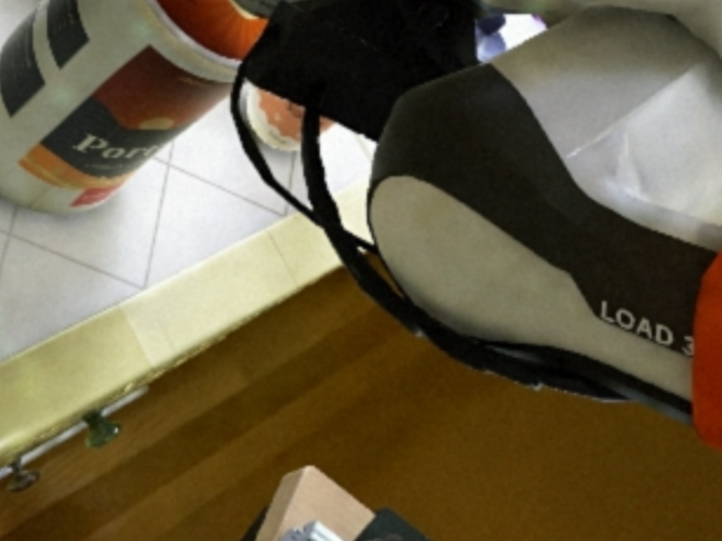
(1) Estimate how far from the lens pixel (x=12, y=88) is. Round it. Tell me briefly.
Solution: In camera coordinates, pixel (x=12, y=88) has a depth of 82 centimeters.
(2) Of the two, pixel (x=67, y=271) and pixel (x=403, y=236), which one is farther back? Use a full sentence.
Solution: In terms of distance to the camera, between pixel (x=67, y=271) and pixel (x=403, y=236) the larger belongs to pixel (x=67, y=271).
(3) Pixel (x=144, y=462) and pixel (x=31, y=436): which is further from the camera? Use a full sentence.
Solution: Comparing how far pixel (x=144, y=462) and pixel (x=31, y=436) are from the camera, the farther is pixel (x=144, y=462).
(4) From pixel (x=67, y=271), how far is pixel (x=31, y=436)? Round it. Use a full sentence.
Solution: In the real scene, pixel (x=67, y=271) and pixel (x=31, y=436) are separated by 12 centimeters, point to point.
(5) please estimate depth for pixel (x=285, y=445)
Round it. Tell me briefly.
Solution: Pixel (x=285, y=445) has a depth from the camera of 209 centimeters.
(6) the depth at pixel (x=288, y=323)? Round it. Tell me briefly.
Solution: The camera's distance to pixel (x=288, y=323) comes out to 218 centimeters.
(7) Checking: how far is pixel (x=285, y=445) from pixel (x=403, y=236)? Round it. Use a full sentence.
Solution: The actual distance between pixel (x=285, y=445) and pixel (x=403, y=236) is close to 168 centimeters.
